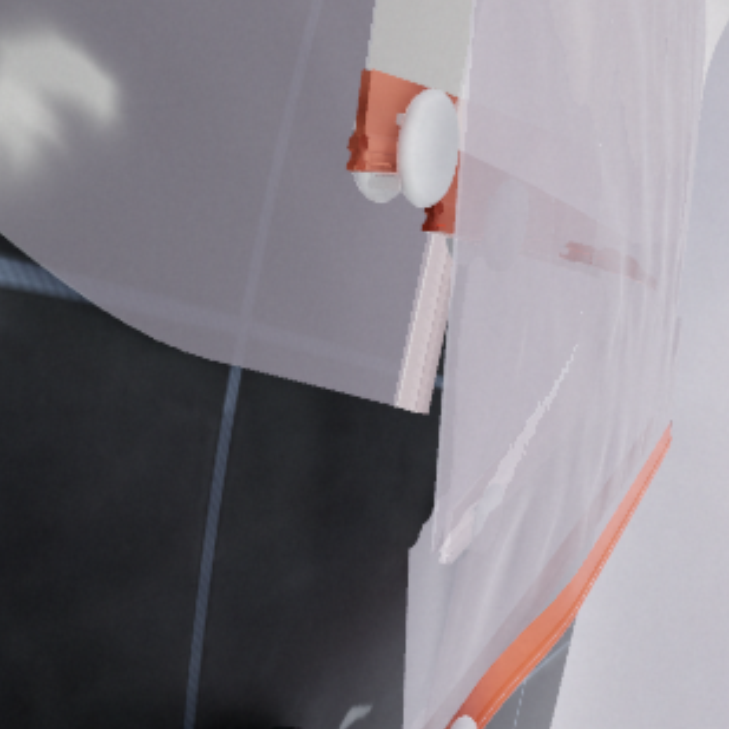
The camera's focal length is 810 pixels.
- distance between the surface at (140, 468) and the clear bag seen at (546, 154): 7.9 centimeters
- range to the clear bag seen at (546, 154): 12.8 centimeters
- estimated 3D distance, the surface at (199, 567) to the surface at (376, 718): 8.6 centimeters
